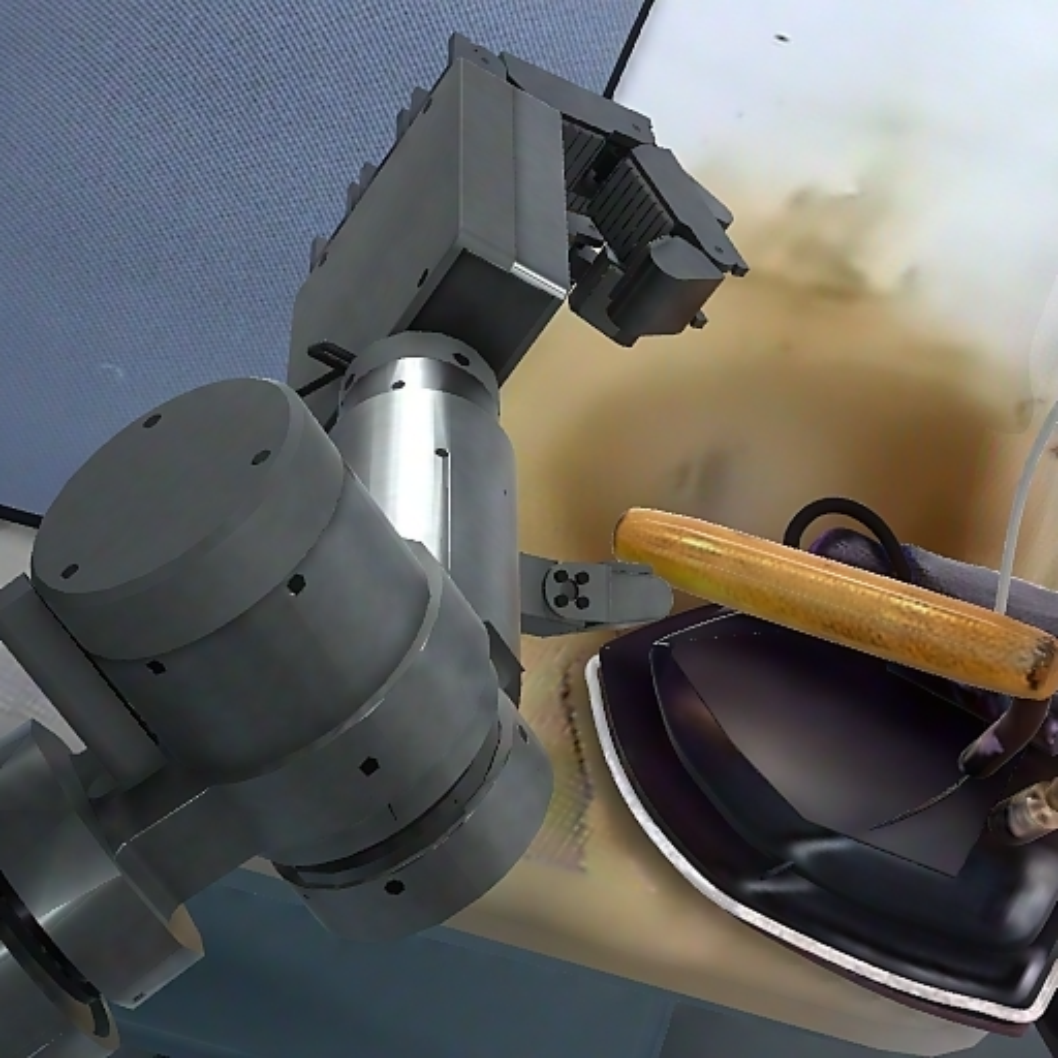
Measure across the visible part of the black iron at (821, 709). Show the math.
Actual span: about 16.2 cm
Endpoints: (821, 498), (821, 966)
Apparent span = 966 - 498 = 468 px
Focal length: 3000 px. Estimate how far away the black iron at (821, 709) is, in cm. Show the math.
Depth = focal length * actual span / apparent span = 3000 * 16.2 / 468 = 103.8 cm
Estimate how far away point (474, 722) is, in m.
0.623
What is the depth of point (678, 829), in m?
1.036
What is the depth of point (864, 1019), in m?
1.032
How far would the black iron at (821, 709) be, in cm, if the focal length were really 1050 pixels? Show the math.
Depth = focal length * actual span / apparent span = 1050 * 16.2 / 468 = 36.3 cm
